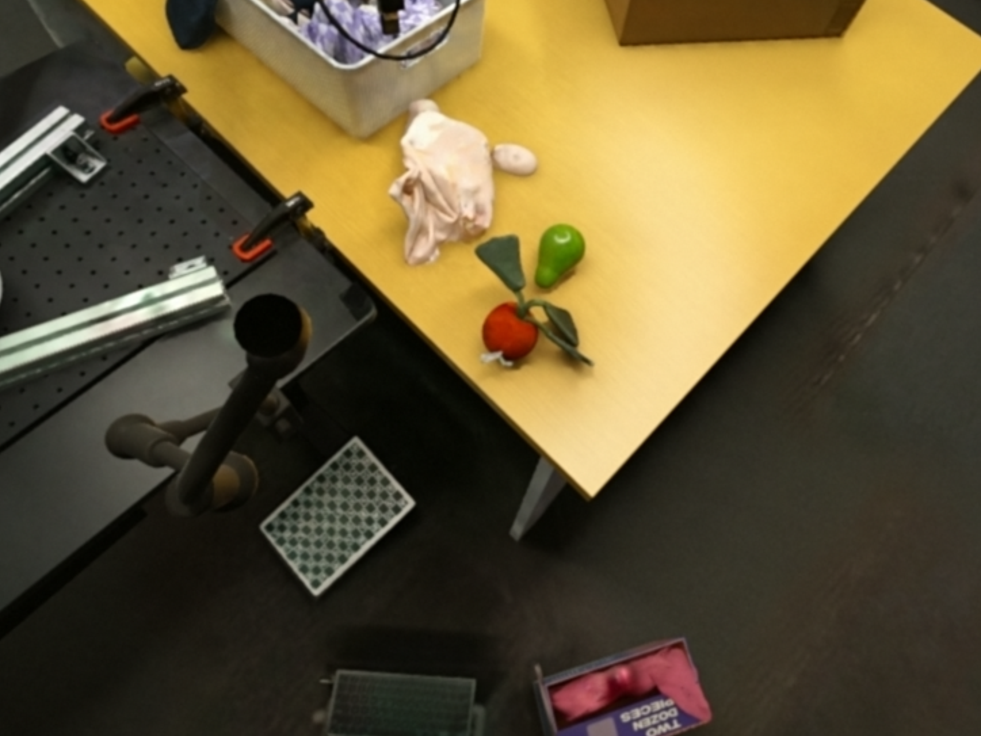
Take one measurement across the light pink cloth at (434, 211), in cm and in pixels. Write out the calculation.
Actual span ≈ 21.8 cm
Opposite edges: (408, 265), (476, 130)
Span in pixels = √((476 − 408)² + (265 − 130)²) = 151 px
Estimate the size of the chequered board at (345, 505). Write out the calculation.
Actual span ≈ 27.4 cm
Opposite edges: (284, 563), (388, 466)
Span in pixels = √((388 − 284)² + (563 − 466)²) = 142 px
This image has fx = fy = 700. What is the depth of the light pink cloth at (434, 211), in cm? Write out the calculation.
Distance from the camera = focal length × actual span ÷ span in pixels = 700 × 21.8 ÷ 151 = 101.1 cm
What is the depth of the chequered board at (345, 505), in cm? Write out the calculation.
Distance from the camera = focal length × actual span ÷ span in pixels = 700 × 27.4 ÷ 142 = 135.1 cm
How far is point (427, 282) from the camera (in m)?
0.98
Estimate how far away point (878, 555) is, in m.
1.65
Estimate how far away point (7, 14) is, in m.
2.01
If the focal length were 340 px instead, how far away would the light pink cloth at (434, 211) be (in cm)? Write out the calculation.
Distance from the camera = focal length × actual span ÷ span in pixels = 340 × 21.8 ÷ 151 = 49.1 cm
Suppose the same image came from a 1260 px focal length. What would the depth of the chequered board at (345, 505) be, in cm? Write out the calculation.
Distance from the camera = focal length × actual span ÷ span in pixels = 1260 × 27.4 ÷ 142 = 243.1 cm
